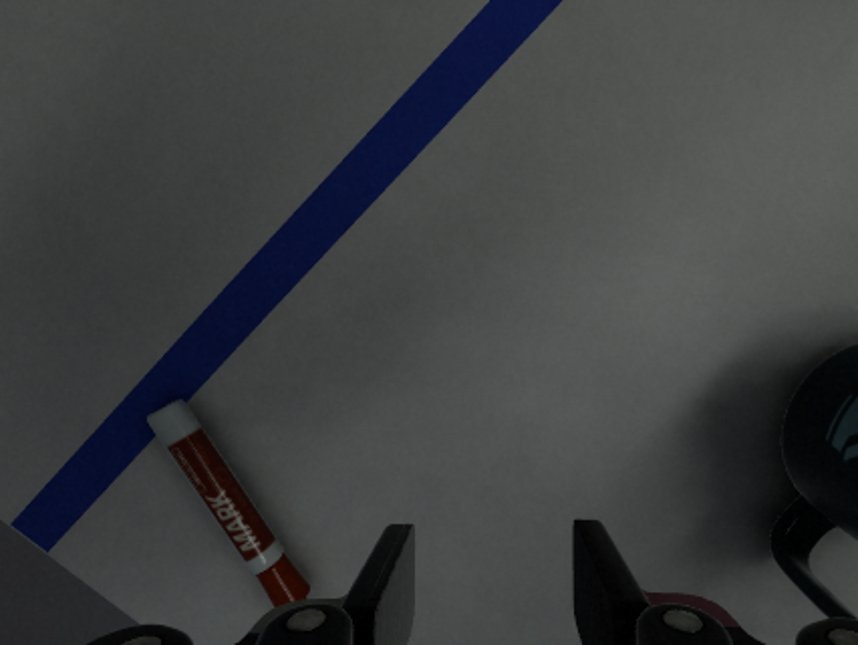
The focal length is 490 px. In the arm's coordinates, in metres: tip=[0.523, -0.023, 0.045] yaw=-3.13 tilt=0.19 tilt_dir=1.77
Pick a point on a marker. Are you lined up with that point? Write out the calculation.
Marker: pixel (190, 436)
Spot straight below the gripper: (484, 393)
Gap right in the picture ≈ -0.135 m
Gap up in the picture ≈ -0.015 m
Picture right, in the arm's axes = (cos(yaw), sin(yaw)) = (cos(-3.13), sin(-3.13)) = (-1.000, -0.012)
Picture up, in the arm's axes = (-sin(yaw), cos(yaw)) = (0.012, -1.000)
Move = gap right · picture right + gap up · picture up = -0.135 · (-1.000, -0.012) + (-0.015) · (0.012, -1.000) = (0.135, 0.017) m
New position = tip + move = (0.523, -0.023) + (0.135, 0.017) = (0.658, -0.006) m
Length of the move = √(0.135² + 0.017²) = 0.136 m
Lined up (within 0.02 m)? 0.136 ≥ 0.02, so no
